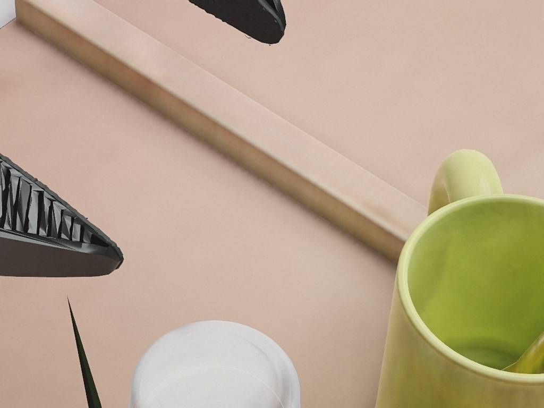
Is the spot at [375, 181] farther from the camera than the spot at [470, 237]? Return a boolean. true
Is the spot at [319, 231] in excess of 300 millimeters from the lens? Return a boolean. true
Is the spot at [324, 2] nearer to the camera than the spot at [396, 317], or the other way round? the spot at [396, 317]
